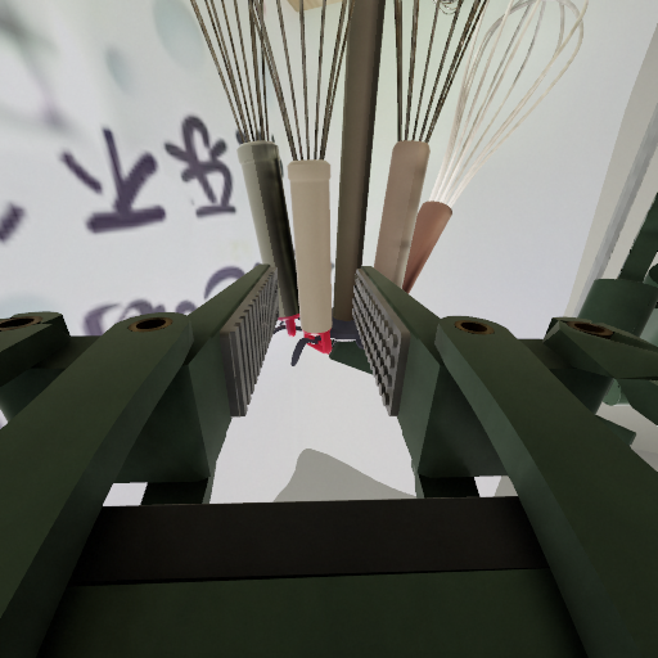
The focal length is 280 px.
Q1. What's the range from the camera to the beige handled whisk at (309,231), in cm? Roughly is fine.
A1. about 15 centimeters

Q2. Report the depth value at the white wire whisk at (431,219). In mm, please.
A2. about 184 millimeters

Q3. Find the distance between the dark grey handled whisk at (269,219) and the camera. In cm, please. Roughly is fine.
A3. about 16 centimeters

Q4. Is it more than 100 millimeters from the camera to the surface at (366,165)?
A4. yes

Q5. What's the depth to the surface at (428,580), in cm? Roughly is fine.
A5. about 2 centimeters

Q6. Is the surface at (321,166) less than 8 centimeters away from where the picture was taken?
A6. no

